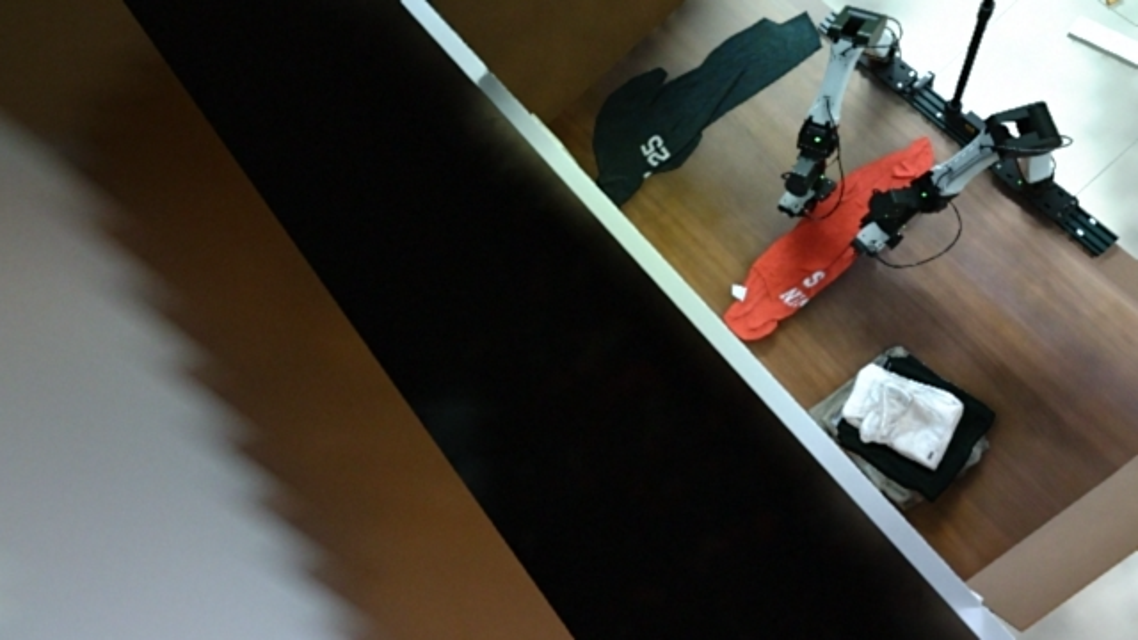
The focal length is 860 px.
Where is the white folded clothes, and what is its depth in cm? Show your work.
Position in the image: (905, 404)
Edges: (888, 445), (914, 382)
Apparent size = √((914 − 888)² + (445 − 382)²) = 68 px
True size ≈ 16.2 cm
Depth = focal length × true size ÷ apparent size = 860 × 16.2 ÷ 68 = 204.9 cm
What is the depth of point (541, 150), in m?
2.056
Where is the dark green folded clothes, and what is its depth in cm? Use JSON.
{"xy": [952, 464], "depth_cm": 193.7}
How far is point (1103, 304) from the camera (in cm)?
195.7
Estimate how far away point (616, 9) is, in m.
2.286
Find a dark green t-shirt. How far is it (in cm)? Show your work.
Position in the image: (658, 137)
Edges: (597, 166), (805, 10)
Apparent size = √((805 − 597)² + (166 − 10)²) = 260 px
True size ≈ 69.7 cm
Depth = focal length × true size ÷ apparent size = 860 × 69.7 ÷ 260 = 230.5 cm
